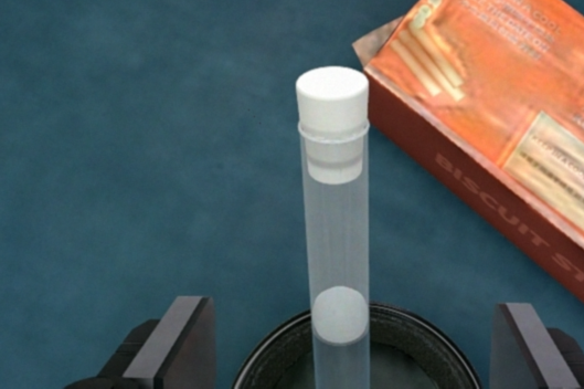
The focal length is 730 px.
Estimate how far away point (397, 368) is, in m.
0.320
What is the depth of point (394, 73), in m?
0.315
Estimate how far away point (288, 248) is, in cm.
34.1
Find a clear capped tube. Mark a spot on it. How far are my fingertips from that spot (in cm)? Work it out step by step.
Where the fingertips would meet: pixel (352, 347), depth ≈ 15.0 cm
Clear capped tube: pixel (341, 351), depth ≈ 23.0 cm
Ahead = object depth - fingertip depth = 23.0 - 15.0 = 8.0 cm
Right of the fingertips ≈ -0.4 cm
Down from the fingertips ≈ 2.1 cm
Total distance = √(ahead² + right² + down²) = √(8.0² + (-0.4)² + 2.1²) = 8.3 cm
